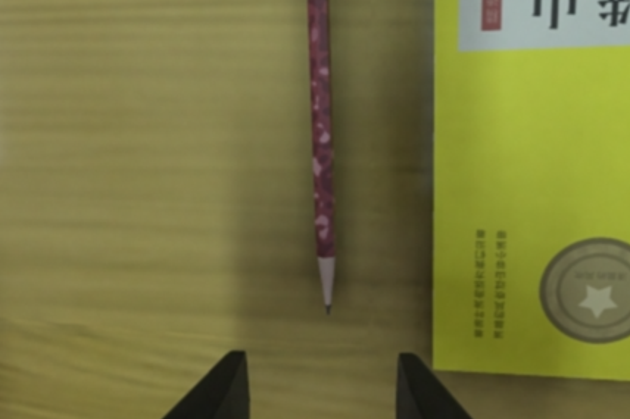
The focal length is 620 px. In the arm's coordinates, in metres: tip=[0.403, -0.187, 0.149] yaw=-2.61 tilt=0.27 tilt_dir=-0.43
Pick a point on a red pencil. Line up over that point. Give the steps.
Red pencil: pixel (318, 62)
Where the gripper would land: (374, 223)
Offset right in the picture ~ -0.018 m
Offset up in the picture ~ 0.054 m
Picture right, in the arm's axes = (cos(yaw), sin(yaw)) = (cos(-2.61), sin(-2.61)) = (-0.862, -0.507)
Picture up, in the arm's axes = (-sin(yaw), cos(yaw)) = (0.507, -0.862)
Move = offset right * picture right + offset up * picture up = -0.018 * (-0.862, -0.507) + 0.054 * (0.507, -0.862) = (0.043, -0.037) m
Goal = tip + move = (0.403, -0.187) + (0.043, -0.037) = (0.446, -0.224) m
Length of the move = sqrt(0.043**2 + (-0.037)**2) = 0.057 m
Already lined up (within 0.02 m)? 0.057 >= 0.02, so no
